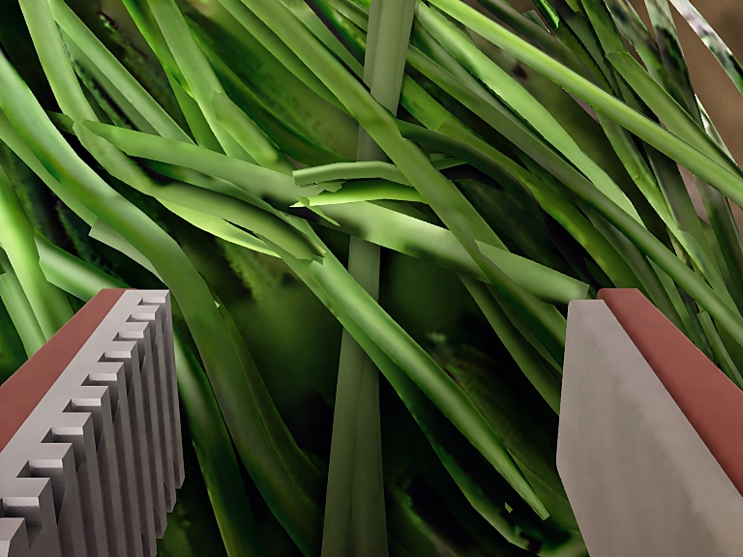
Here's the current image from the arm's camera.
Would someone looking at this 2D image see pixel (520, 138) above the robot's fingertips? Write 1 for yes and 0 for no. 1
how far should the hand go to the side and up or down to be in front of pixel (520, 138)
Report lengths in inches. right: 1.0, up: 0.4
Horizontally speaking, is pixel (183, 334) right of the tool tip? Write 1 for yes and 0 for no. 0
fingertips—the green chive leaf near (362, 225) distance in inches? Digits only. 2.4
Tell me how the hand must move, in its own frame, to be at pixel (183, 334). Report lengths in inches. left: 1.2, down: 0.7, forward: 2.2
